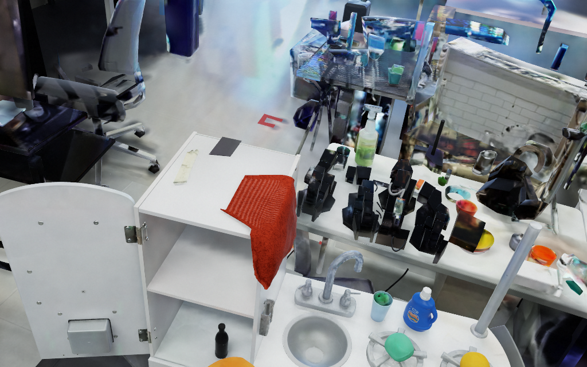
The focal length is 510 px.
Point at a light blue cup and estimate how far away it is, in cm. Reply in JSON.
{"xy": [378, 312], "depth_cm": 124.4}
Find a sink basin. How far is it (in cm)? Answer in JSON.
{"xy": [323, 346], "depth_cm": 125.6}
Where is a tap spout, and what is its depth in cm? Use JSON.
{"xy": [333, 264], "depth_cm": 121.6}
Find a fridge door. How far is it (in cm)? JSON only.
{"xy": [68, 274], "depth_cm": 104.2}
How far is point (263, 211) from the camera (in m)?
0.969
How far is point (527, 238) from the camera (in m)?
1.074
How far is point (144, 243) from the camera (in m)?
1.015
